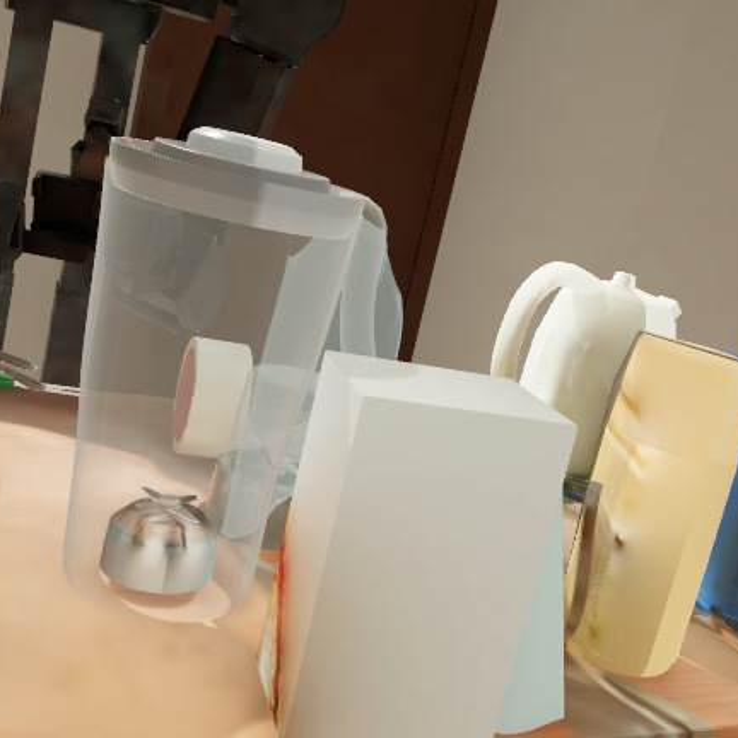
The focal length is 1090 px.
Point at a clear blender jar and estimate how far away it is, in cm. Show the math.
Location: (210, 407)
Edge pixels: (209, 618), (266, 140)
Span in the image = sqrt((266 - 209)^2 + (618 - 140)^2) = 481 px
True span ≈ 26.8 cm
Distance = focal length * true span / span in the image = 1090 * 26.8 / 481 = 60.7 cm
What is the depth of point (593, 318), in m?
1.034
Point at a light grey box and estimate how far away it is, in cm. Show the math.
Location: (378, 639)
Edge pixels: (283, 533), (534, 589)
Span in the image = sqrt((534 - 283)^2 + (589 - 533)^2) = 257 px
True span ≈ 13.2 cm
Distance = focal length * true span / span in the image = 1090 * 13.2 / 257 = 56.0 cm
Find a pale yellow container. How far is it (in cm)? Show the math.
Location: (650, 535)
Edge pixels: (586, 490), (718, 524)
Span in the image = sqrt((718 - 586)^2 + (524 - 490)^2) = 136 px
True span ≈ 8.8 cm
Distance = focal length * true span / span in the image = 1090 * 8.8 / 136 = 70.5 cm
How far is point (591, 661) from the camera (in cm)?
68.9
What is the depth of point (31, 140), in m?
1.243
